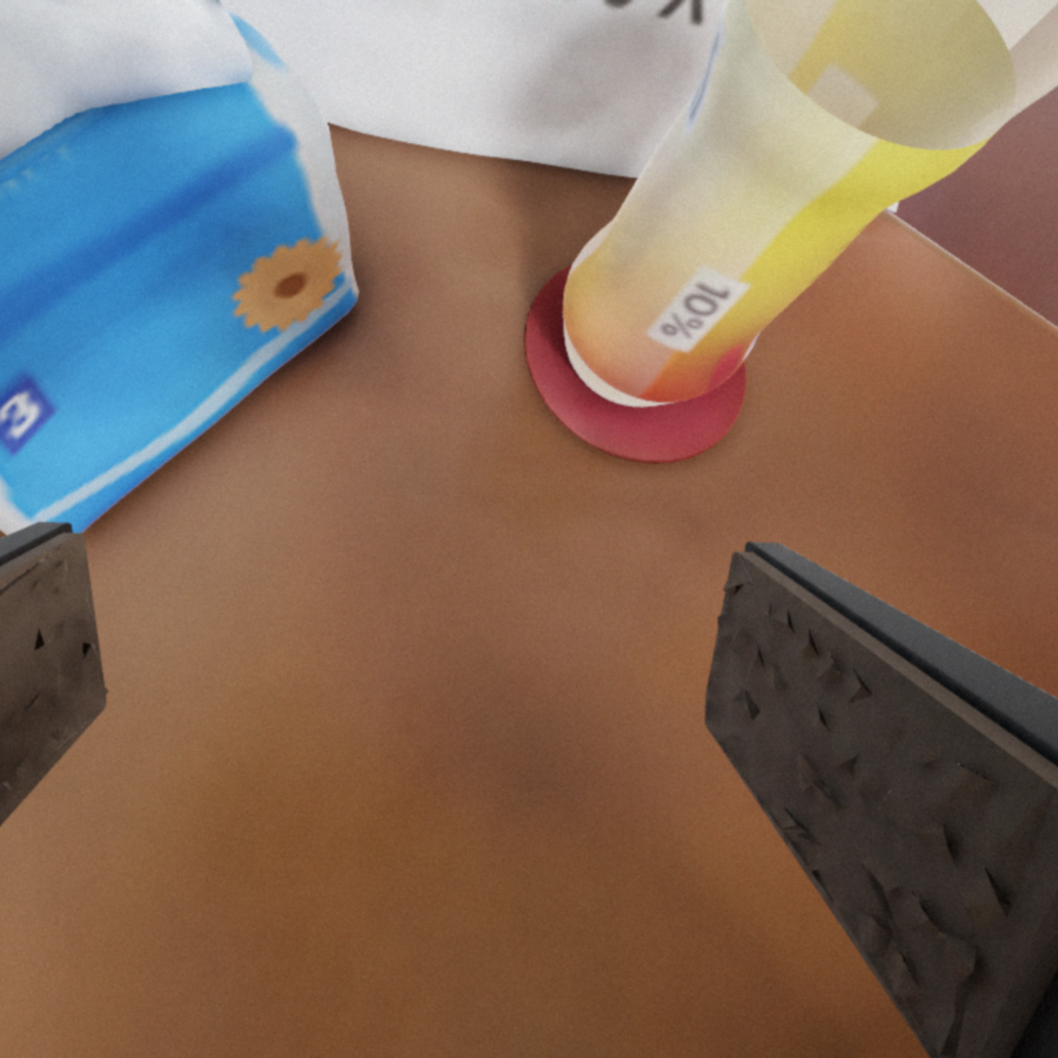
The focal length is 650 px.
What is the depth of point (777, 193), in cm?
15.1
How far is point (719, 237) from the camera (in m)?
0.17
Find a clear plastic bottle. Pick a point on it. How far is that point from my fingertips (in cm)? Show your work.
Where the fingertips would meet: pixel (406, 631), depth ≈ 8.4 cm
Clear plastic bottle: pixel (681, 289), depth ≈ 18.6 cm
Ahead = object depth - fingertip depth = 18.6 - 8.4 = 10.2 cm
Right of the fingertips ≈ 7.4 cm
Down from the fingertips ≈ -8.2 cm
Distance = √(ahead² + right² + down²) = √(10.2² + 7.4² + (-8.2)²) = 15.0 cm
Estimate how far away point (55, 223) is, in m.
0.15
